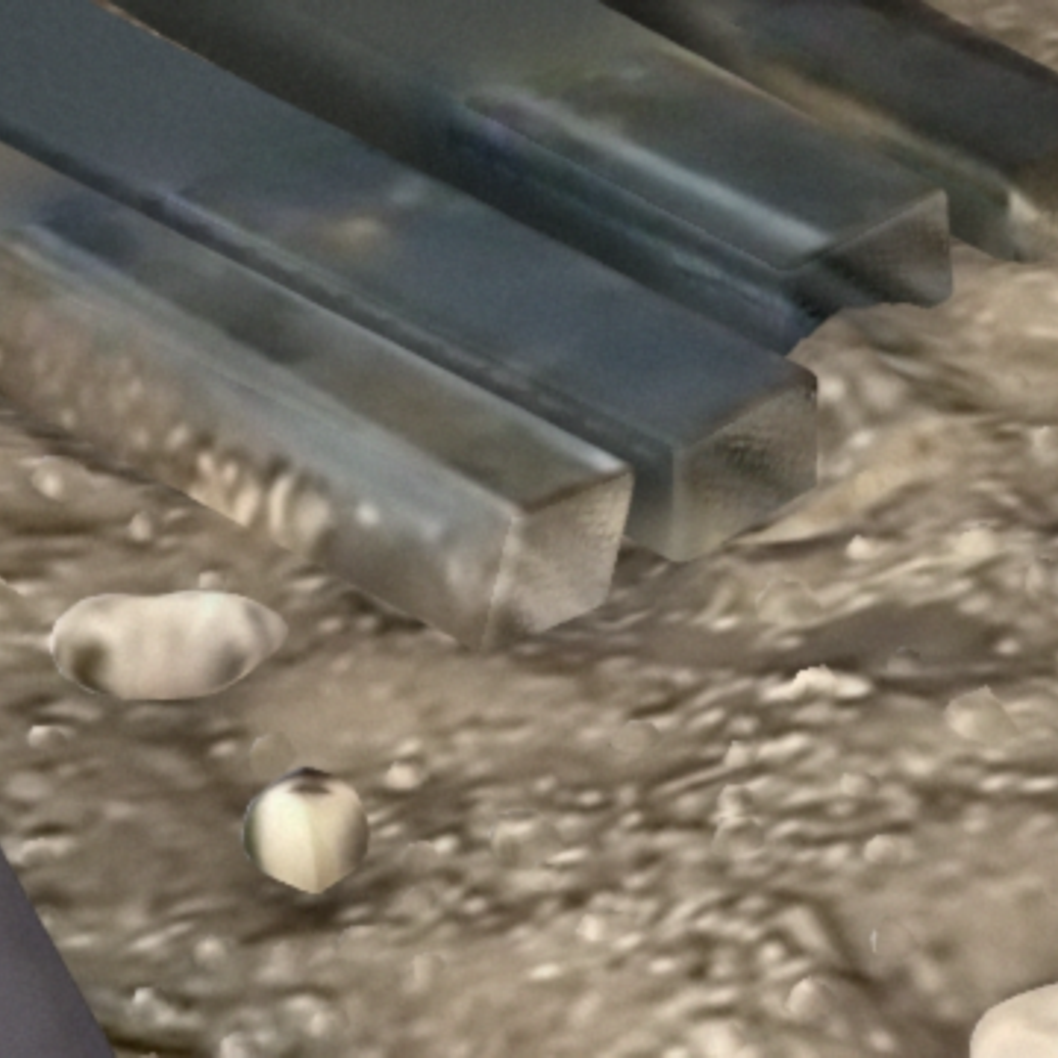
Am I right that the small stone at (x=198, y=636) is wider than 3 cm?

no

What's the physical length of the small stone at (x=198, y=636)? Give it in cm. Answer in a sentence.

It comes to about 2.9 cm.

